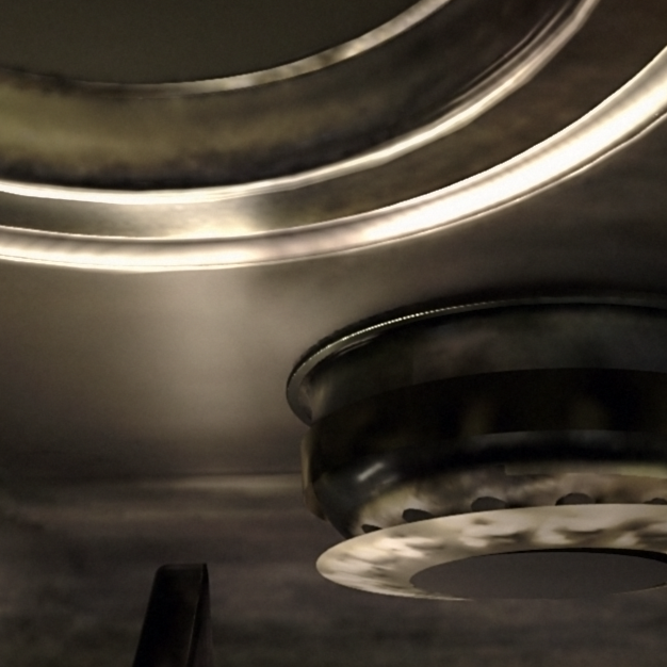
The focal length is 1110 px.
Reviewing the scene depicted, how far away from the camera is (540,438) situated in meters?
0.15

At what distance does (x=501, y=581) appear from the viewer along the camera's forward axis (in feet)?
0.58

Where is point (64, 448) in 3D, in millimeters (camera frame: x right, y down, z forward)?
(-54, 23, 221)

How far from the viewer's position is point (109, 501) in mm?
251

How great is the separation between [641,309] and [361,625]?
132 mm

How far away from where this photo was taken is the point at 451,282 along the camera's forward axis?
14.9 cm

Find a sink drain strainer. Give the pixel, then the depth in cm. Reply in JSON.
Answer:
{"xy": [423, 449], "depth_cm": 15.3}

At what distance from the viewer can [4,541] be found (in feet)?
0.85

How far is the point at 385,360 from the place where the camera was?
16.1 centimetres

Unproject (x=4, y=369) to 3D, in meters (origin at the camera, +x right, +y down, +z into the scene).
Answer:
(-0.053, 0.006, 0.179)

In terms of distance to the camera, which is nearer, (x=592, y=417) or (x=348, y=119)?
(x=348, y=119)

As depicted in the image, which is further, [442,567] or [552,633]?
[552,633]

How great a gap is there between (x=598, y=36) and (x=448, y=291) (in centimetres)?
5.3

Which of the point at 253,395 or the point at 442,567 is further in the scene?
the point at 253,395

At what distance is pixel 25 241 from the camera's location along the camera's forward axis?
139mm

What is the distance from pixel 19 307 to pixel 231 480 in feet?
0.31

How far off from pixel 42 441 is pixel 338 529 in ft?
0.23

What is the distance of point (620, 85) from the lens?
0.361 feet
